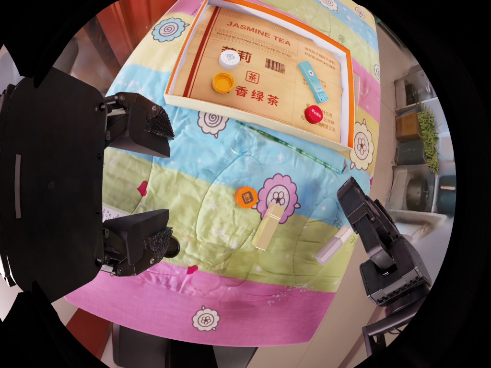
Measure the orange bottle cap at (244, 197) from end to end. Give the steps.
Actual size ≈ 3.2 cm
Edges: (233, 197), (257, 197)
Size in the image = 257 - 233 = 24 px
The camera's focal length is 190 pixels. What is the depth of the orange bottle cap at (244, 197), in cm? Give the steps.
Distance = focal length × actual size / size in the image = 190 × 3.2 / 24 = 25.3 cm
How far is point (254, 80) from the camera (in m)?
0.268
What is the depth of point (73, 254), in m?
0.048
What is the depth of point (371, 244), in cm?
14.5
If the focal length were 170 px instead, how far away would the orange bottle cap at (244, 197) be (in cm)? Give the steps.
Distance = focal length × actual size / size in the image = 170 × 3.2 / 24 = 22.7 cm
